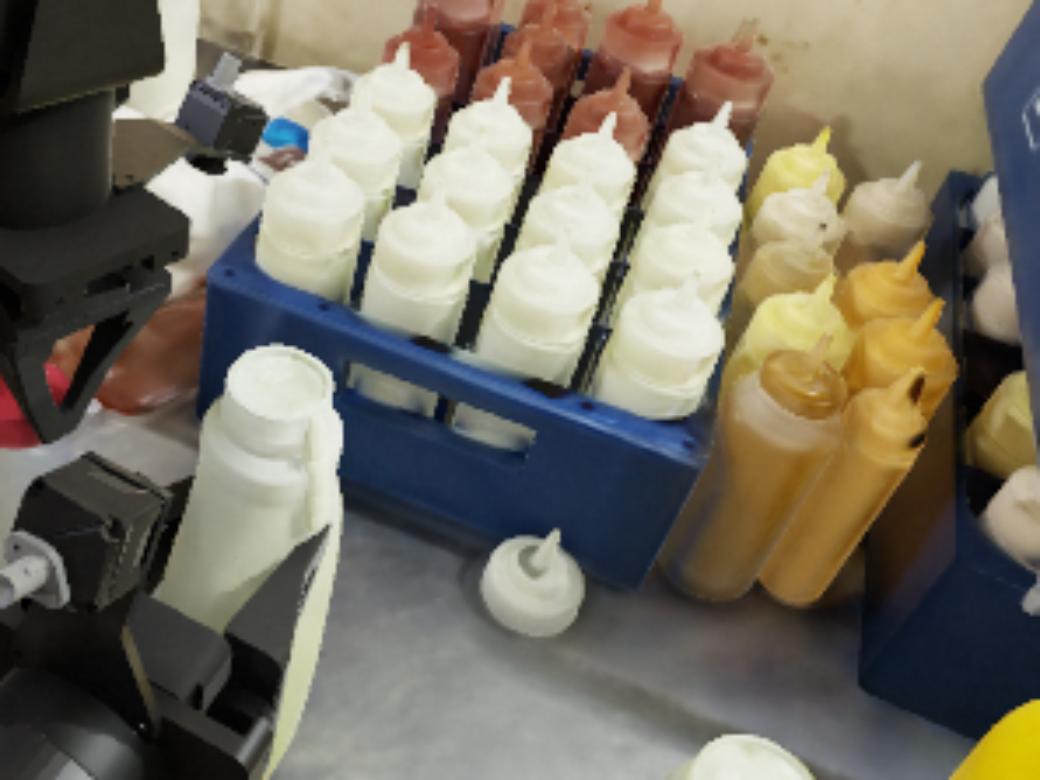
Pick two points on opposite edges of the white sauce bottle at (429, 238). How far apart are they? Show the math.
Physical size: about 8.5 cm
Edge pixels: (405, 328), (445, 181)
Apparent size = sqrt((445 - 405)^2 + (328 - 181)^2) = 152 px
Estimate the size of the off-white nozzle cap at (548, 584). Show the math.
Physical size: about 5.7 cm
Edge pixels: (483, 584), (584, 584)
Apparent size = 584 - 483 = 101 px
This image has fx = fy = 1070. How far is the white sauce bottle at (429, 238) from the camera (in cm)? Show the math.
Depth = focal length * physical size / apparent size = 1070 * 8.5 / 152 = 59.8 cm
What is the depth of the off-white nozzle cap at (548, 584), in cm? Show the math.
Depth = focal length * physical size / apparent size = 1070 * 5.7 / 101 = 60.4 cm
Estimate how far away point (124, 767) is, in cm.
28.0
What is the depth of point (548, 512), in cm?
60.4
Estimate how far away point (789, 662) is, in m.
0.60
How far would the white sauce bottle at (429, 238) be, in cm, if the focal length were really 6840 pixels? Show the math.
Depth = focal length * physical size / apparent size = 6840 * 8.5 / 152 = 382.5 cm
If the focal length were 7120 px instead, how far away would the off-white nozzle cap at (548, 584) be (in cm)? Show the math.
Depth = focal length * physical size / apparent size = 7120 * 5.7 / 101 = 401.8 cm
